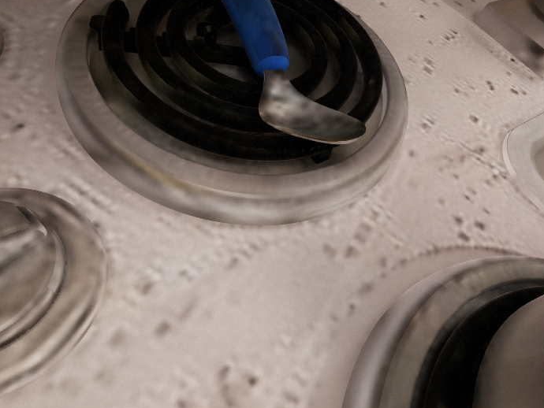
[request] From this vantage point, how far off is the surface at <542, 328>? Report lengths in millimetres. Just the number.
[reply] 71
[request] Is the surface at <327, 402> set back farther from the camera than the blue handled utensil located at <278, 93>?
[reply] No
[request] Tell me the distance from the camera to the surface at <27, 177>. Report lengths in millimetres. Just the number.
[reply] 110
